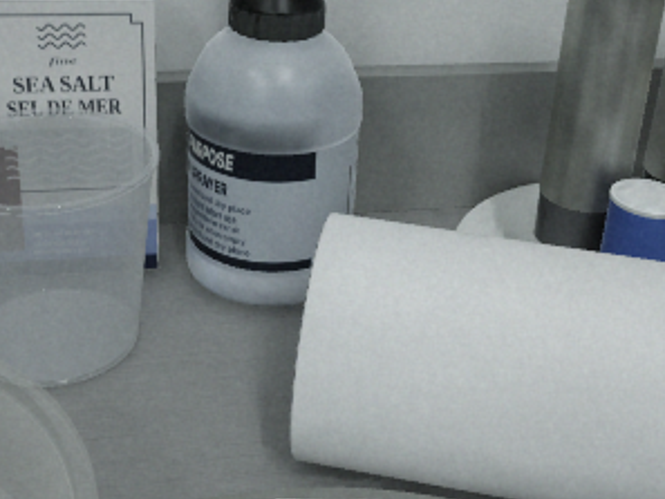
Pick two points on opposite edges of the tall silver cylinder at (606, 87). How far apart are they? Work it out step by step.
True size ≈ 4.9 cm
Edge pixels: (555, 79), (646, 95)
Size in the image = √((646 − 555)² + (95 − 79)²) = 92 px
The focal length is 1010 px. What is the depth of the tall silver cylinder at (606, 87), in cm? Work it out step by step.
Distance = focal length × true size / size in the image = 1010 × 4.9 / 92 = 53.8 cm
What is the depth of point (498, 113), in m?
0.681
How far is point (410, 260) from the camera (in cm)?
44.6
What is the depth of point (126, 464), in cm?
46.4
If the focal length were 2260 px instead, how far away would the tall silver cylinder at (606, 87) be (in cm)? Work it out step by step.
Distance = focal length × true size / size in the image = 2260 × 4.9 / 92 = 120.4 cm
